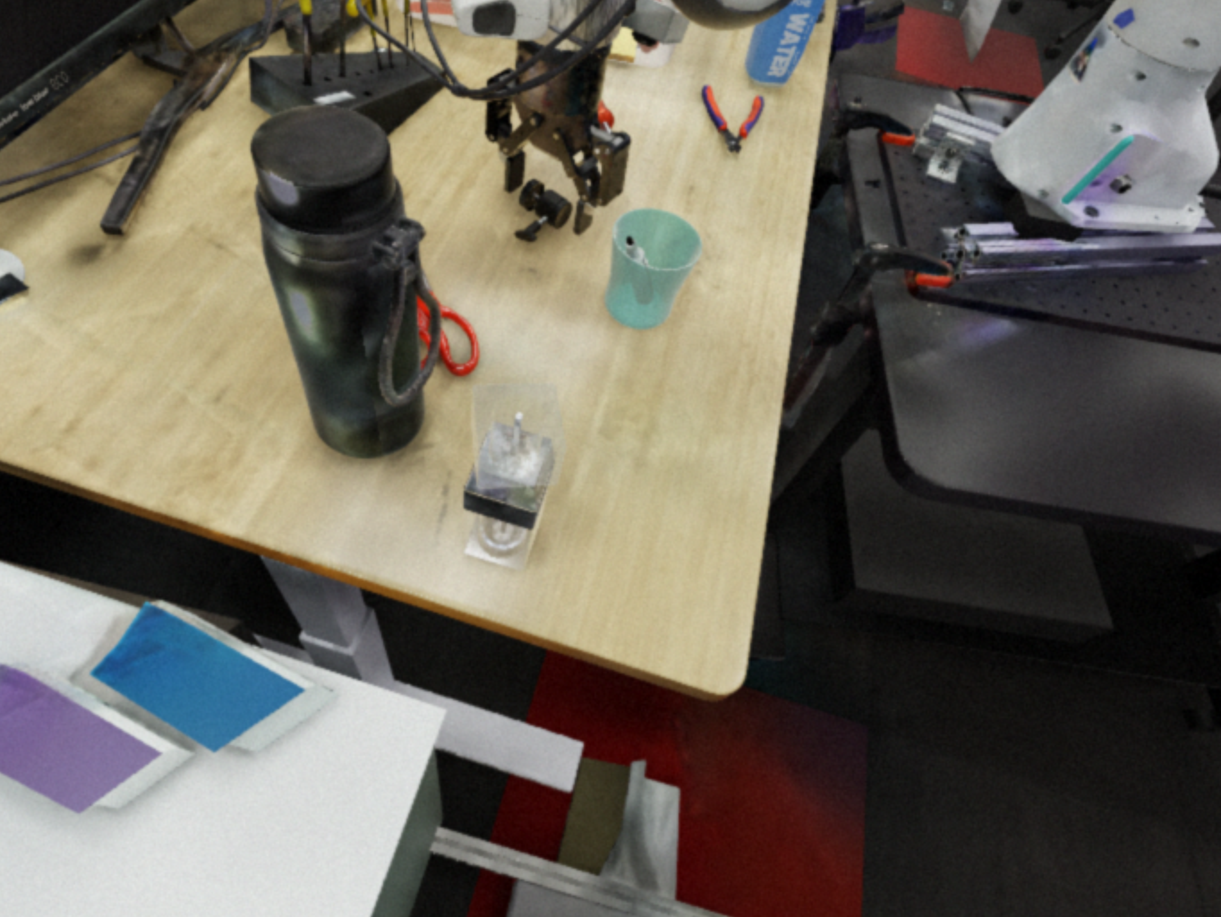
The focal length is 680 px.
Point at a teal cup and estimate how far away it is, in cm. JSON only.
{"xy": [668, 235], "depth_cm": 60.3}
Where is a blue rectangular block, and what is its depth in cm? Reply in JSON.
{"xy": [269, 702], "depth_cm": 42.1}
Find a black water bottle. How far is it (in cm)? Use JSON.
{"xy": [367, 391], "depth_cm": 44.5}
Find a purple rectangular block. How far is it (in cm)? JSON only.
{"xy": [56, 740], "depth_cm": 39.4}
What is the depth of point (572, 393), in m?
0.57
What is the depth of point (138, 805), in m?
0.41
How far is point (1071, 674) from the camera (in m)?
1.39
